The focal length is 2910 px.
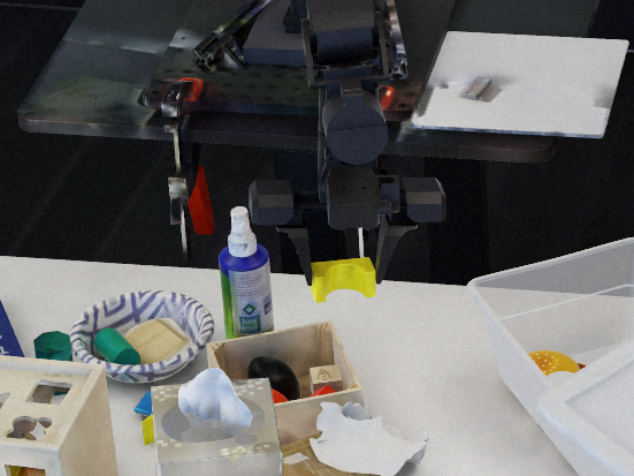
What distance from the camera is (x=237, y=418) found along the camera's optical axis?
261.6cm

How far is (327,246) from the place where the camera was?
3303 mm

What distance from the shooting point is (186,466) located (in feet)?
8.46

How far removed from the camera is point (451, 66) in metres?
3.23

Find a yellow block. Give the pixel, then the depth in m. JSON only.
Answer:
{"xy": [338, 272], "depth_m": 2.846}

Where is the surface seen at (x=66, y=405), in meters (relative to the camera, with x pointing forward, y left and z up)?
(2.751, 0.237, -0.158)

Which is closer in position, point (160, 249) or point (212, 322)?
point (212, 322)

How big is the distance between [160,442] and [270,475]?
0.10 meters

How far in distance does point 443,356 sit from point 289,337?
16.7cm

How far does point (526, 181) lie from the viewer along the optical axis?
477.7 centimetres

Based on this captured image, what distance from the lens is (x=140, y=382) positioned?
3001mm

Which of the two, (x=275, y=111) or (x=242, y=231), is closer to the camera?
(x=242, y=231)

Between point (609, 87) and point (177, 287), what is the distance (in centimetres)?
51.8

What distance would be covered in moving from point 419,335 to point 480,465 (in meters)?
0.24

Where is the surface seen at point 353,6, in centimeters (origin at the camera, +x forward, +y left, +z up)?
(273.2, -3.5, 21.7)

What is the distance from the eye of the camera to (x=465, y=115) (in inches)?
123.32

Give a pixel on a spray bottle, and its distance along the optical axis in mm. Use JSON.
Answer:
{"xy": [241, 276], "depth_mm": 2933}

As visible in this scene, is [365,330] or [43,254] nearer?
[365,330]

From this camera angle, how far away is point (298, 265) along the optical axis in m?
3.33
